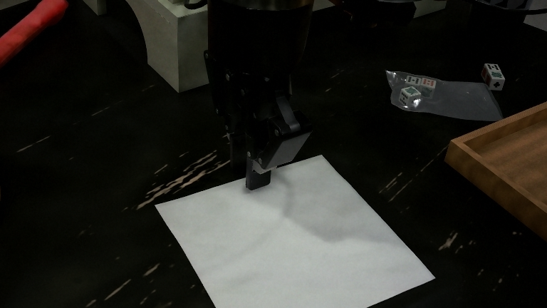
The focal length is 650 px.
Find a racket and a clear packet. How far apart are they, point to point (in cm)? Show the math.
Racket: at (16, 37), depth ≈ 69.0 cm
Clear packet: at (454, 103), depth ≈ 68.0 cm
Offset in the image plane ≈ 46.8 cm
Depth offset = 69.0 − 68.0 = 1.0 cm
Straight-line distance = √(offset in the image plane² + depth offset²) = √(46.8² + 1.0²) = 46.8 cm
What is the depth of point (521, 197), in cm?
55.7
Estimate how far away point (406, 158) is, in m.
0.623
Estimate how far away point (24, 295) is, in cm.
46.4
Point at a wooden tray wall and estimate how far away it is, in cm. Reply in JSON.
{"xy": [518, 119], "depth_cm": 64.6}
